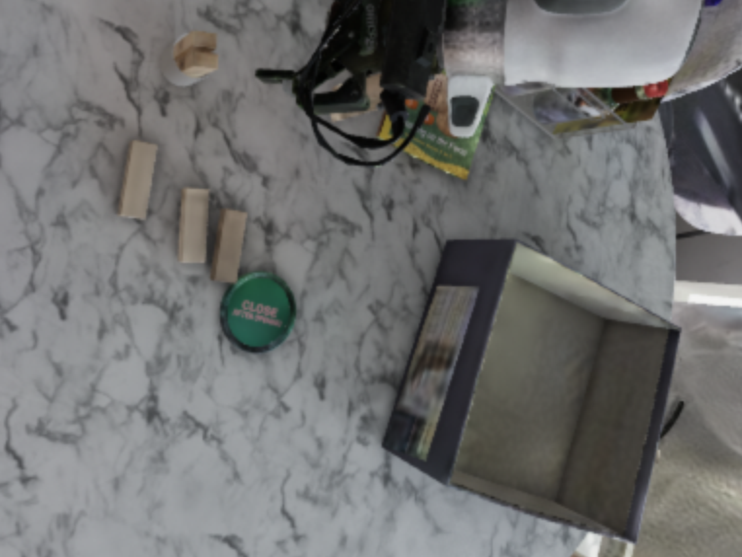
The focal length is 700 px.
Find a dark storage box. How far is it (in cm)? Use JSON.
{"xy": [497, 330], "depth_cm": 89.4}
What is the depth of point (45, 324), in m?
0.652
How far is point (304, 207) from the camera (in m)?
0.783
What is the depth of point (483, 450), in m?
0.872
